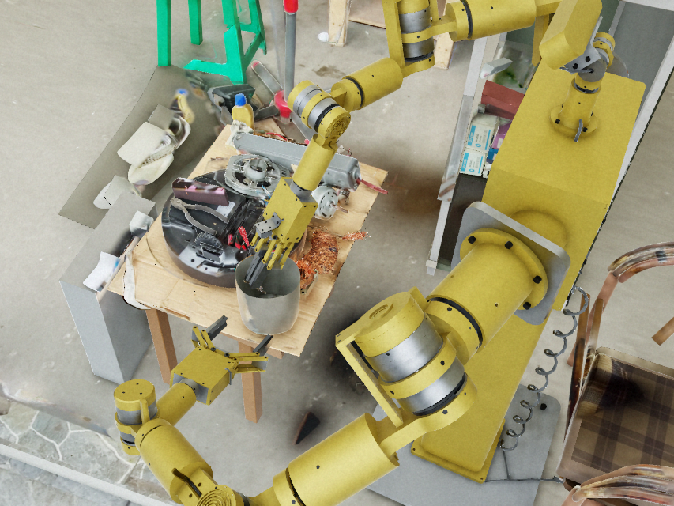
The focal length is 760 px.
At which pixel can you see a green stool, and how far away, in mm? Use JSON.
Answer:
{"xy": [229, 12], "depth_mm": 2559}

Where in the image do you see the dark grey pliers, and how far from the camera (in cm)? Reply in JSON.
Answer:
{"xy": [181, 206], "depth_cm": 174.3}

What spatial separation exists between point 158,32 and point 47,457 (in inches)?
60.13

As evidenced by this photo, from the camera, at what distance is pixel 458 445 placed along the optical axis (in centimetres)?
181.9

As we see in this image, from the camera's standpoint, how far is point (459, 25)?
1.432 meters

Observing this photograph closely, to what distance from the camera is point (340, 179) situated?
5.842 ft

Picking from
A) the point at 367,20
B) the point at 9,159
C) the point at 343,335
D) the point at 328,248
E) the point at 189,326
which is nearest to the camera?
the point at 343,335

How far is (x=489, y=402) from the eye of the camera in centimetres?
163.5

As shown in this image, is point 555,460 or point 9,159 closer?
point 555,460

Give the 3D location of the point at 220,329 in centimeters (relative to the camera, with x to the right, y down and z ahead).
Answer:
(-23.3, 15.3, 151.6)

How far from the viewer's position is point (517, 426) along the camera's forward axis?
77.78 inches

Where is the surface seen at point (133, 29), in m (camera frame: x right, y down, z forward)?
(-0.832, -0.915, 3.100)

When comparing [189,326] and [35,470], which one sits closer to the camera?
[35,470]

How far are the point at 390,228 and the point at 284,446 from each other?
0.825 meters

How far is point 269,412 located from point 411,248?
71.8cm

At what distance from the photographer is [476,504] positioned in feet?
6.017

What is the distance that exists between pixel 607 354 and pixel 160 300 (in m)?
1.027

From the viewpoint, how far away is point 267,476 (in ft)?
6.176

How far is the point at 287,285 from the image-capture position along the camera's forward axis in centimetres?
163.9
